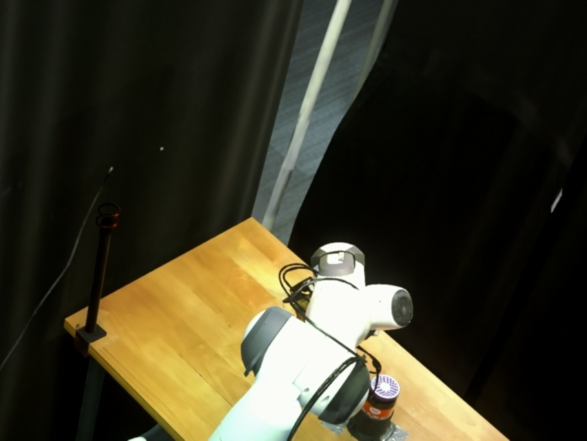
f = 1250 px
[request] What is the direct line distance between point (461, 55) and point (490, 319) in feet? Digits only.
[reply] 2.2
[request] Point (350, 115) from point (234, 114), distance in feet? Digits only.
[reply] 1.1
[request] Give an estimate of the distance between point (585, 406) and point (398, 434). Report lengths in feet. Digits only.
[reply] 1.7
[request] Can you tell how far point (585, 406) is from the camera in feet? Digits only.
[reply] 9.7
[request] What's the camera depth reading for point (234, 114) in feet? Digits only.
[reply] 9.4
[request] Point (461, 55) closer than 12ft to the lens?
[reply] Yes
